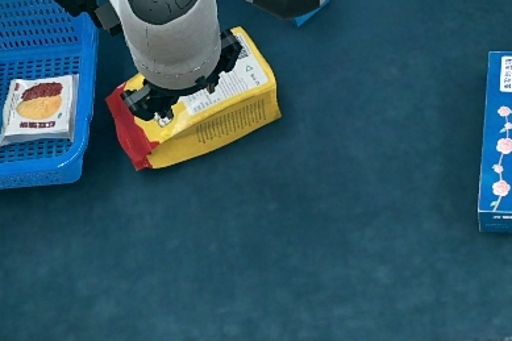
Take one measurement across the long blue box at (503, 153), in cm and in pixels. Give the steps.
Physical span ≈ 21.7 cm
Edge pixels: (500, 231), (509, 51)
Apparent span = √((509 - 500)² + (231 - 51)²) = 180 px
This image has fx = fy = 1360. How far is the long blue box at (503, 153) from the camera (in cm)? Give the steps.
Distance = focal length · physical span / apparent span = 1360 · 21.7 / 180 = 164.0 cm
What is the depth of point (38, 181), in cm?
159.8
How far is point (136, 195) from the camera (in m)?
1.606
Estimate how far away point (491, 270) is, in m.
1.510
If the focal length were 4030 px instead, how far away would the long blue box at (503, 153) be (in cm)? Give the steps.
Distance = focal length · physical span / apparent span = 4030 · 21.7 / 180 = 485.8 cm
